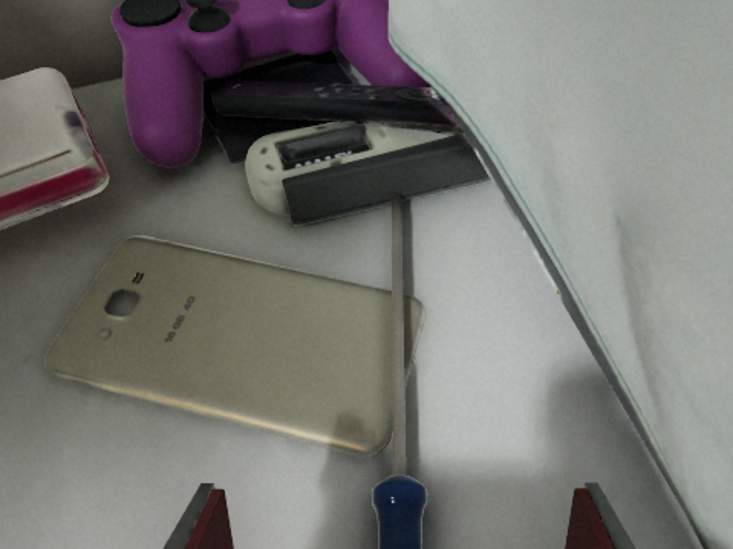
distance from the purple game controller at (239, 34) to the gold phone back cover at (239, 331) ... 6.5 inches
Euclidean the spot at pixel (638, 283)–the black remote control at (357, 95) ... 7.3 inches
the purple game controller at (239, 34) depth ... 12.4 inches
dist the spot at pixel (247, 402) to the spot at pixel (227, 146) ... 5.8 inches
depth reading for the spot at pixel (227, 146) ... 12.2 inches
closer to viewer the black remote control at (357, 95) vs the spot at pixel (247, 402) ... the spot at pixel (247, 402)
